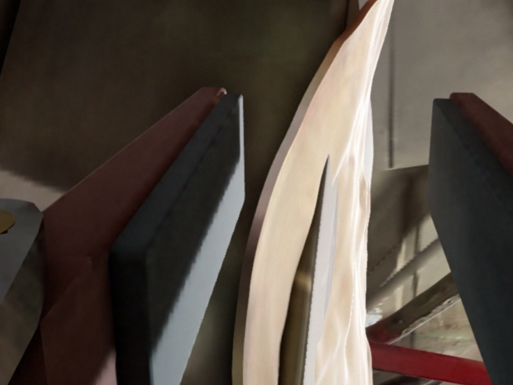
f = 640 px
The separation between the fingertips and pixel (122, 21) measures 0.082 m.
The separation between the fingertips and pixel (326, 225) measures 0.047 m.
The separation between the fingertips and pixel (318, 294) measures 0.050 m.
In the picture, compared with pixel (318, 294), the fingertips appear higher.
